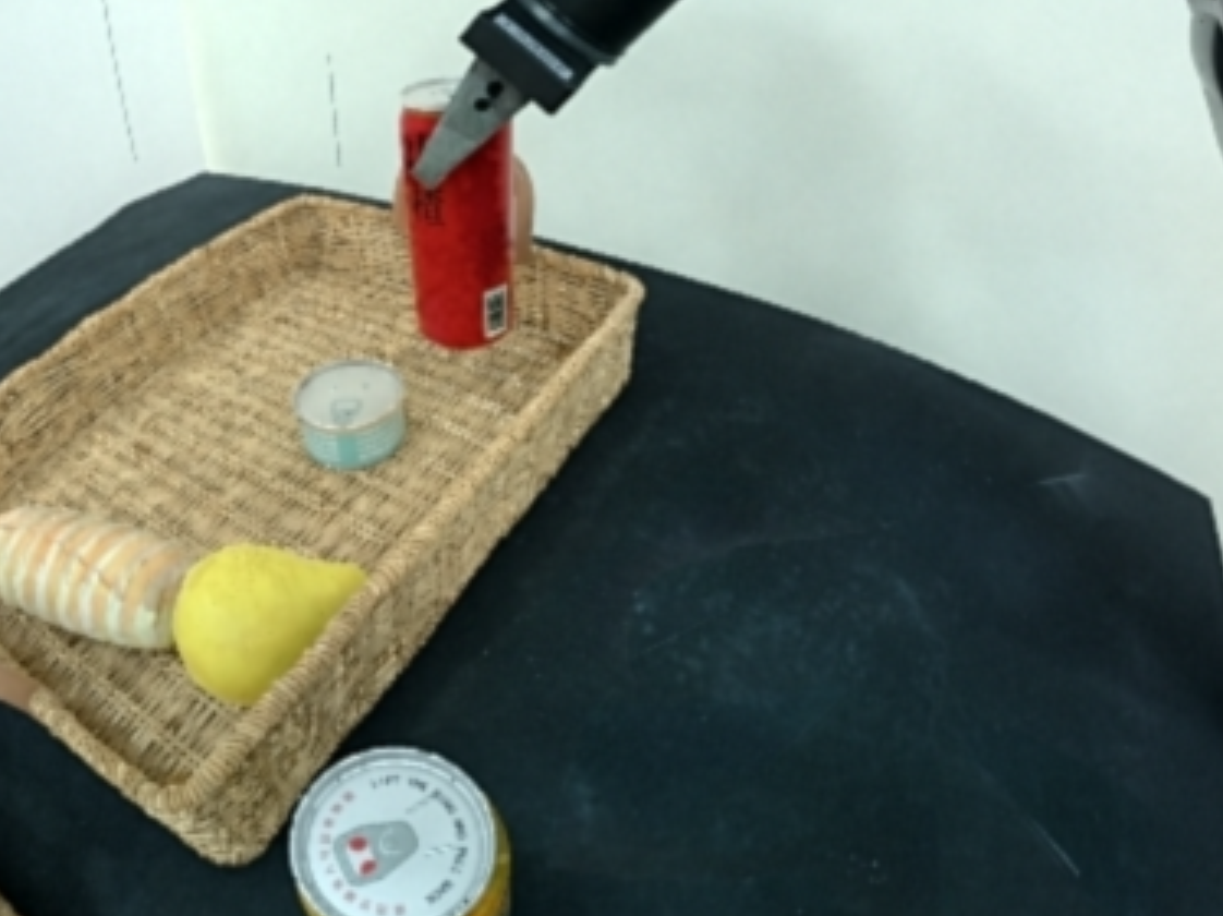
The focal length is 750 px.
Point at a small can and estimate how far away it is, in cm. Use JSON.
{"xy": [354, 440], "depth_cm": 37.9}
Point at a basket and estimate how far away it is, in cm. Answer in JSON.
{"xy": [194, 479], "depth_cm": 38.7}
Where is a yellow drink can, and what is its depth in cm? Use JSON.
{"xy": [423, 894], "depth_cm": 18.2}
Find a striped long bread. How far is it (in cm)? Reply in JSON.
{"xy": [145, 580], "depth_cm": 29.1}
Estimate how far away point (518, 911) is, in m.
0.26
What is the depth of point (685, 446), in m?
0.43
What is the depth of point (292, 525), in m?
0.37
